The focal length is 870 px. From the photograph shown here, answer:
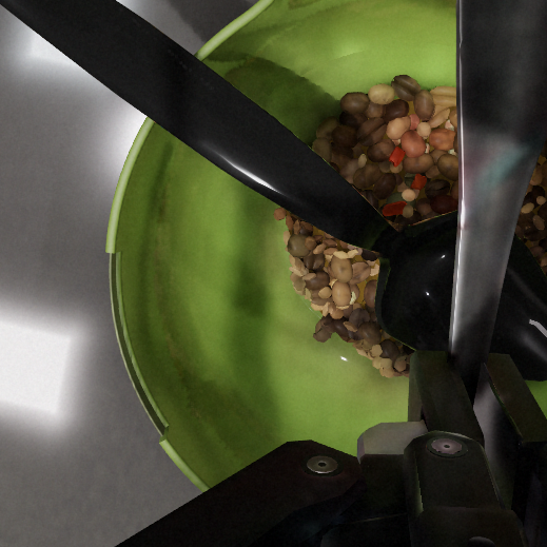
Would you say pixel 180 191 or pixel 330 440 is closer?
pixel 180 191

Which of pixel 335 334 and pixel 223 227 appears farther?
pixel 335 334

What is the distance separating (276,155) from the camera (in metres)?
0.255

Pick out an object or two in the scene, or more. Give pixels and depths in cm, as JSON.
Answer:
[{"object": "black spoon", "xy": [210, 105], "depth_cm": 24.5}]

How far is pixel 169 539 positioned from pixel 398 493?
3.6 centimetres

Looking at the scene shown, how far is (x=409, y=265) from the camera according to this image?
12.54 inches

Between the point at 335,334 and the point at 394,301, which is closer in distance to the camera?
the point at 394,301

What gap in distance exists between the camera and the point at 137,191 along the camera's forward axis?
270 mm

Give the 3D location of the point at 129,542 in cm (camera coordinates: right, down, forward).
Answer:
(-1.7, 3.1, 10.1)

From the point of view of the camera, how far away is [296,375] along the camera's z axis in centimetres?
34.0

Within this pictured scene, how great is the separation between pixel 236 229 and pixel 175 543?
23.5cm

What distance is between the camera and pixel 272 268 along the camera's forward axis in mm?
342

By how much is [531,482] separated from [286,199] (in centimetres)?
14.4

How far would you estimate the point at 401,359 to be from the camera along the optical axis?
1.107 ft

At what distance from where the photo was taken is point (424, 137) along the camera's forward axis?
0.321 metres

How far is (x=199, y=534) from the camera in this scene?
0.337ft

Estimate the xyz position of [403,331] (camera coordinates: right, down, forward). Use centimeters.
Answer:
(4.8, 2.1, 32.0)

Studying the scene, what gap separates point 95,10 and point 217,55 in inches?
1.70
